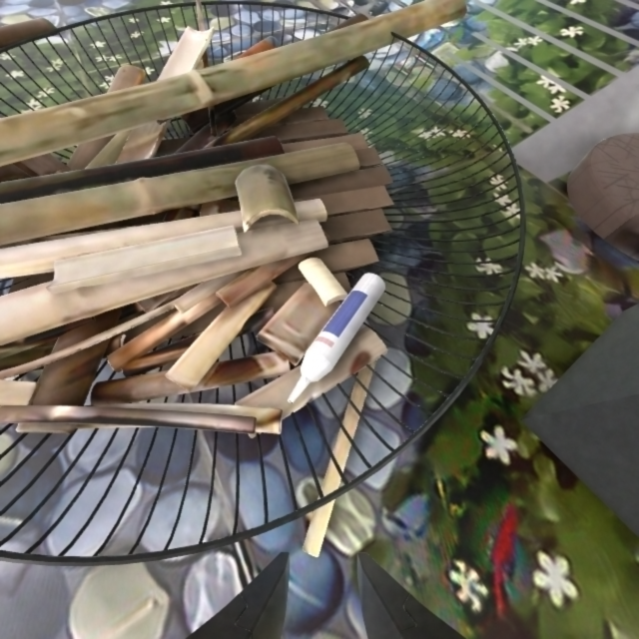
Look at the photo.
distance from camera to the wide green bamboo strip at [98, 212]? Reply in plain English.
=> From where the picture was taken, the wide green bamboo strip at [98, 212] is about 0.197m away.
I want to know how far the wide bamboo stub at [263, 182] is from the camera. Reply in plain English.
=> The wide bamboo stub at [263, 182] is at a depth of 0.200m.
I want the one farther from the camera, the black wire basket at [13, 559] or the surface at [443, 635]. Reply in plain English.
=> Ranking the black wire basket at [13, 559] and the surface at [443, 635] by depth, the farther comes out as the black wire basket at [13, 559].
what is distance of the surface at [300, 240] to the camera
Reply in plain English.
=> The camera sees the surface at [300, 240] at a depth of 0.199m.
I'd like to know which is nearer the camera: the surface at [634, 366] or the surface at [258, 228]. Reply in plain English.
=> When the surface at [634, 366] and the surface at [258, 228] are compared by distance to the camera, the closer is the surface at [634, 366].
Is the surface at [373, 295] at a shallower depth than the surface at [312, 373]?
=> No
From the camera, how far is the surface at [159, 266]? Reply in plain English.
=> The surface at [159, 266] is at a depth of 0.172m.
